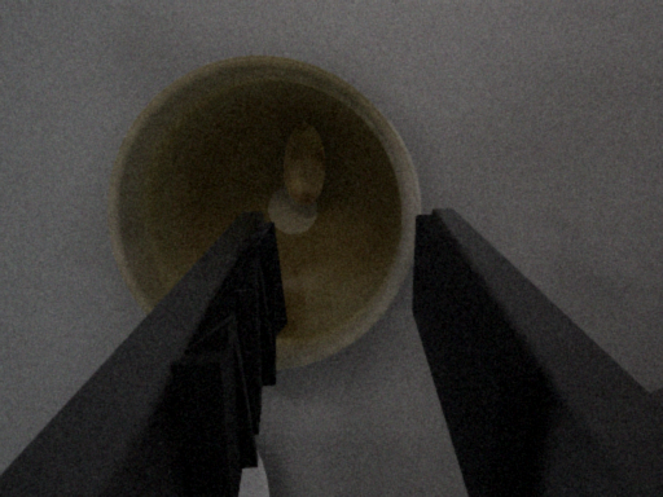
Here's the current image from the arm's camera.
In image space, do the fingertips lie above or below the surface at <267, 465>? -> Above
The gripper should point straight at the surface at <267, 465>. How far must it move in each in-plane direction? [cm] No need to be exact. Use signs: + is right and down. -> (-3, +10)
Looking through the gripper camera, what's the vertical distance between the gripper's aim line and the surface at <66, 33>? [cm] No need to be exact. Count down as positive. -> -5
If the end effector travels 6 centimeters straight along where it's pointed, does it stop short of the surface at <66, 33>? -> Yep
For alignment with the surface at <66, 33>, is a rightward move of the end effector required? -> Nope
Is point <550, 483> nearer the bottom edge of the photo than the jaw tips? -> Yep
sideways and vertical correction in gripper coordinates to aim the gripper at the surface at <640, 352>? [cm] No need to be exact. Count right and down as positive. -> (+10, +5)
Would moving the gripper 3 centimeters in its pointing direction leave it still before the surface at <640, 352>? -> Yep
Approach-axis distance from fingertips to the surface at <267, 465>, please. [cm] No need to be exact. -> 5
